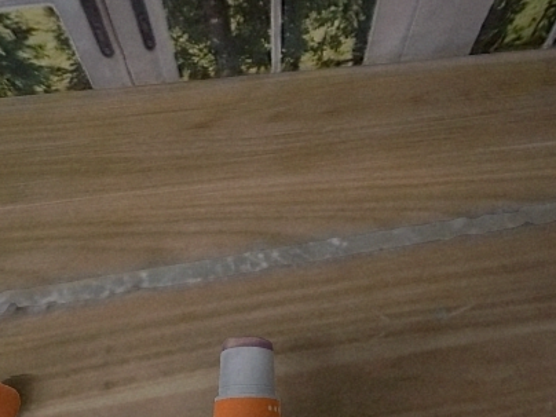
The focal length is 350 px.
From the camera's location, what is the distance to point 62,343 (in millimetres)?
228

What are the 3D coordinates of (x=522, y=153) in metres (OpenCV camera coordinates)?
(0.242, -0.054, 0.374)

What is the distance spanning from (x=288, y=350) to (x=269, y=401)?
0.102 meters

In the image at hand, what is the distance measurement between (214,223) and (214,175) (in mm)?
57

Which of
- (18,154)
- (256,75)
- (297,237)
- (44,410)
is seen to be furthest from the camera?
(256,75)

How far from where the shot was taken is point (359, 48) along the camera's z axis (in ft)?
1.525

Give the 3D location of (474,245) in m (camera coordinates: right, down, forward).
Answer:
(0.159, 0.031, 0.299)

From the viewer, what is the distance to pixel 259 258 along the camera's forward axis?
0.280 meters

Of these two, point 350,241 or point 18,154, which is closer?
point 350,241

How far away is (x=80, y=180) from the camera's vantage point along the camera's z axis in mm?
321

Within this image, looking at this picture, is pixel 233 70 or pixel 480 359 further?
pixel 233 70

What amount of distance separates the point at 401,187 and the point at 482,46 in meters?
0.312

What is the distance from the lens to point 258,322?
246 mm

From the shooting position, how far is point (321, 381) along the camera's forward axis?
0.224 metres

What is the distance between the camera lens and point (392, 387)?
8.86 inches

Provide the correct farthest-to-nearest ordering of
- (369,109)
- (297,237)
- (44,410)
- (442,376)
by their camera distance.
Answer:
(369,109)
(297,237)
(442,376)
(44,410)

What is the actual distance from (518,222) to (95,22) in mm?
442

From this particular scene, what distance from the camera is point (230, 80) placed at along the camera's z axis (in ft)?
1.423

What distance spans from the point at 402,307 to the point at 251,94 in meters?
0.285

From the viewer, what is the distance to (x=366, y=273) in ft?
0.909

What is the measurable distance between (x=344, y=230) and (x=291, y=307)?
0.085 metres

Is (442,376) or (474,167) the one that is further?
(474,167)

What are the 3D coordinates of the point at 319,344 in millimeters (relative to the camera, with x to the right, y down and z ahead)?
(28, 93, 239)
